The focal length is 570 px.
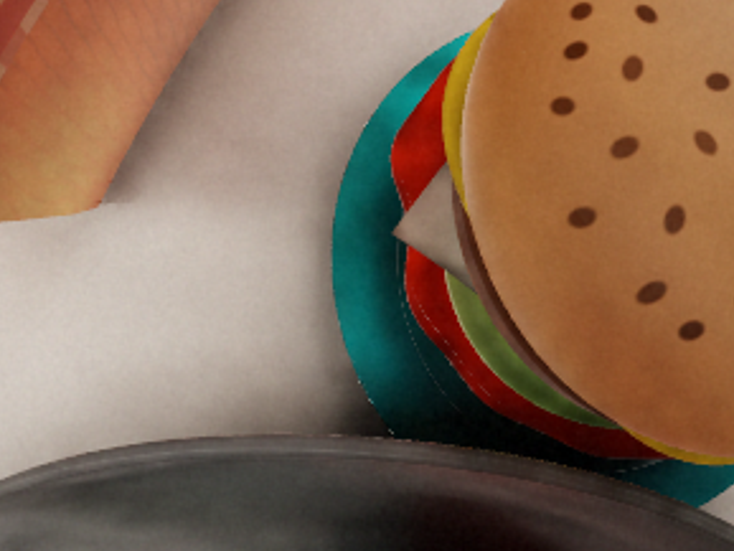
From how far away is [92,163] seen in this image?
0.10 metres

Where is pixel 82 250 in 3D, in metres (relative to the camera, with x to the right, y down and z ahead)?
(-0.061, -0.006, 0.111)

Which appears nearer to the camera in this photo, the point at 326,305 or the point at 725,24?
the point at 725,24

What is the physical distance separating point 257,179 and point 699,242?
87 millimetres

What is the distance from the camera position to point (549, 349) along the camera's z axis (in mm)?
51

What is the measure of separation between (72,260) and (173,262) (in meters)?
0.03

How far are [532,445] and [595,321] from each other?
0.06 m

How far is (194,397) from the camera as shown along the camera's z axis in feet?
0.34

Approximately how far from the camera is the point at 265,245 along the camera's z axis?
108 millimetres

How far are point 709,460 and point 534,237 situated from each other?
3.7 centimetres

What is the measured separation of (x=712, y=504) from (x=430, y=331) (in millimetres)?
73

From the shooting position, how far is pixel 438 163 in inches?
3.39

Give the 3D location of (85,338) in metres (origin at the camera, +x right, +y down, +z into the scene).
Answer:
(-0.059, 0.012, 0.108)

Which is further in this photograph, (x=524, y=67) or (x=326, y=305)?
(x=326, y=305)

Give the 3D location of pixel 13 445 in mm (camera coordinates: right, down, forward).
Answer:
(-80, 36, 106)

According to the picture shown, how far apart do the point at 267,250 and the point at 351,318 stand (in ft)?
0.08

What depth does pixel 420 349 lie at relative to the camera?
96 millimetres

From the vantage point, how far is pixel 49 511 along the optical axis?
7.8cm

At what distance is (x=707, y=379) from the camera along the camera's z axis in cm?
4.1

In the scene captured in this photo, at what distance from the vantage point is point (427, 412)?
9.3 cm
